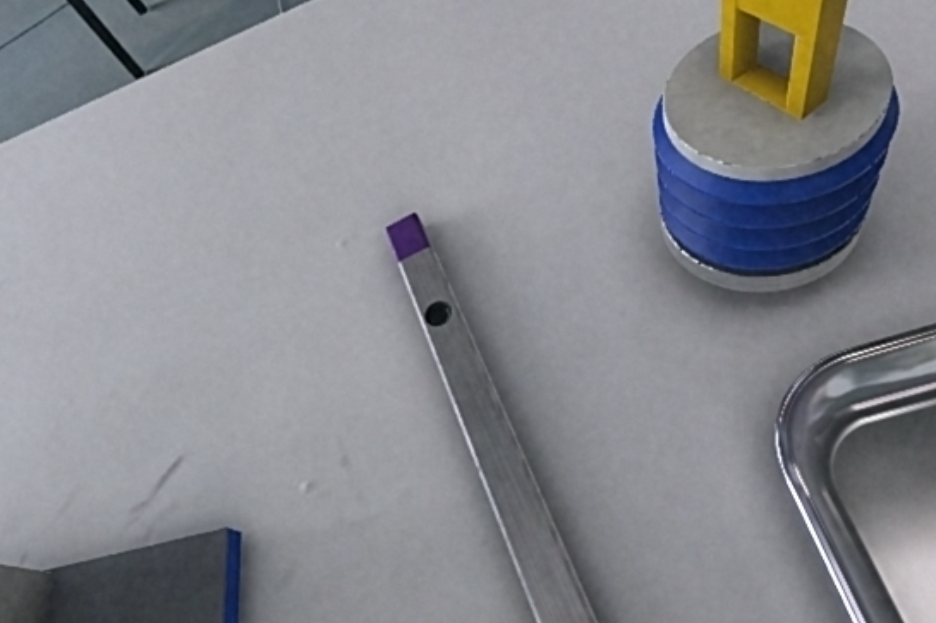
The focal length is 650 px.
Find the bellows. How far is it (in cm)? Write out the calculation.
Location: (759, 98)
Endpoints: (668, 79), (887, 154)
Size in the image = sqrt((887 - 668)^2 + (154 - 79)^2) = 231 px
Real size: about 5.4 cm
Depth = focal length * real size / size in the image = 650 * 5.4 / 231 = 15.2 cm
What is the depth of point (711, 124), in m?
0.159
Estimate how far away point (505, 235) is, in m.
0.246
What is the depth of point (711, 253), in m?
0.184
